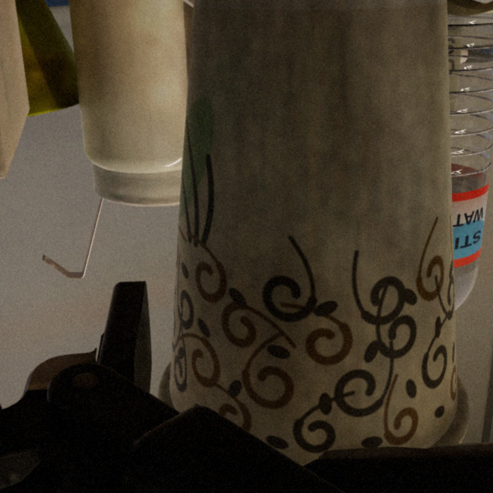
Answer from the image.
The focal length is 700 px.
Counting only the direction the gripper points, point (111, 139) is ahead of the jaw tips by 215 millimetres.
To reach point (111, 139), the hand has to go left.
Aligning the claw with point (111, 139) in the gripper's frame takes 73 millimetres to the left and 13 millimetres down.
